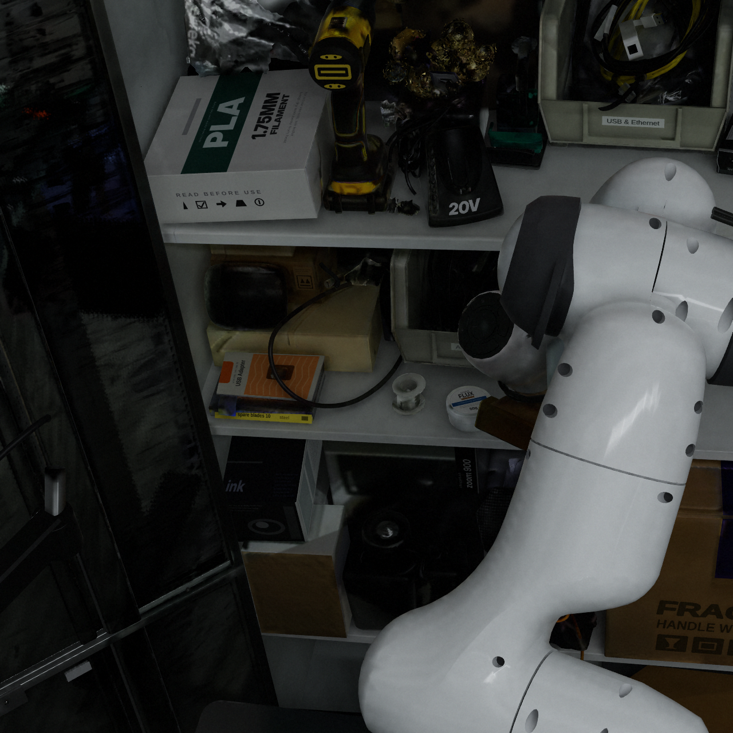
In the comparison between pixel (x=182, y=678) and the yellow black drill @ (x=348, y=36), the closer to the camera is the yellow black drill @ (x=348, y=36).
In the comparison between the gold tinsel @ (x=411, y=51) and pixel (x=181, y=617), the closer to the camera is the gold tinsel @ (x=411, y=51).
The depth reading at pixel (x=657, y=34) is 1.63 m.
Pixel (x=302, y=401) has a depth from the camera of 1.80 m.
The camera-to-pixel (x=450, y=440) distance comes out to 1.79 m.
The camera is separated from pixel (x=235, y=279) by 1.85 m.
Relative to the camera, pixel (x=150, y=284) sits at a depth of 1.63 m.
